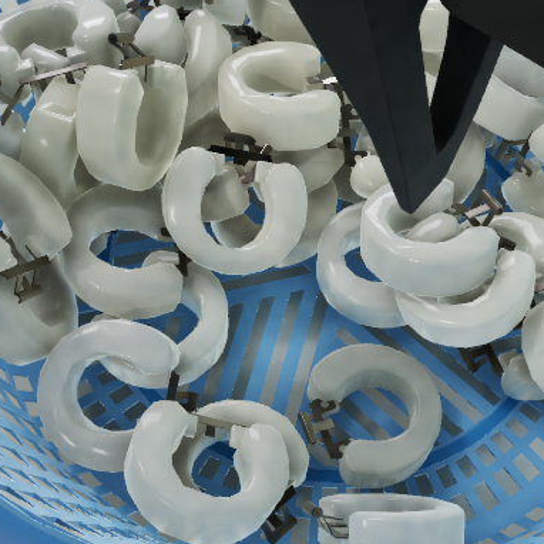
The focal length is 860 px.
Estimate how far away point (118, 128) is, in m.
0.224
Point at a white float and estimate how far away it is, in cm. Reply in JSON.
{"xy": [373, 365], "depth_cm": 24.9}
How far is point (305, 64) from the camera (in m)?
0.266
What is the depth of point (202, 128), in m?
0.272
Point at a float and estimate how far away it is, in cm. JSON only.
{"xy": [255, 66], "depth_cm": 26.4}
